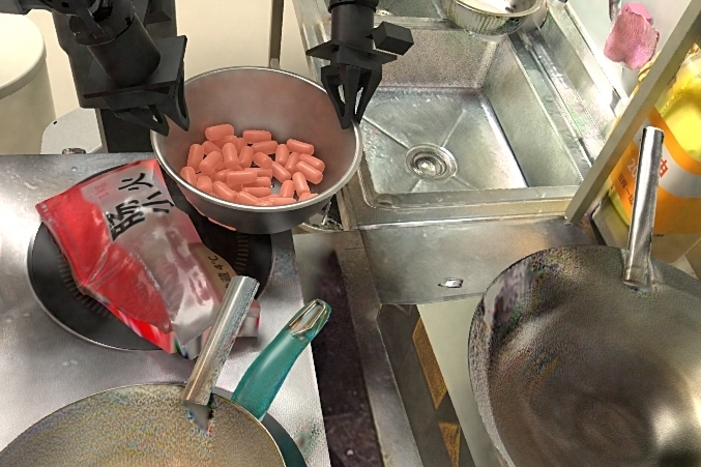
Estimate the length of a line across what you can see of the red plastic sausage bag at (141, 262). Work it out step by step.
True size ≈ 13.9 cm
Edge pixels: (92, 297), (194, 226)
Size in the image = √((194 - 92)² + (297 - 226)²) = 124 px
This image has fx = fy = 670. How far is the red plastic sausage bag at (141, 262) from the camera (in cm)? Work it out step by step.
Depth = focal length × true size / size in the image = 670 × 13.9 / 124 = 75.1 cm
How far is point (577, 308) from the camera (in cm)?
84.2
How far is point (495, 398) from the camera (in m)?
0.718
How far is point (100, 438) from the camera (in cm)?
59.4
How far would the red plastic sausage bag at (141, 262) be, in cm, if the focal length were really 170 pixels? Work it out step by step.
Depth = focal length × true size / size in the image = 170 × 13.9 / 124 = 19.1 cm
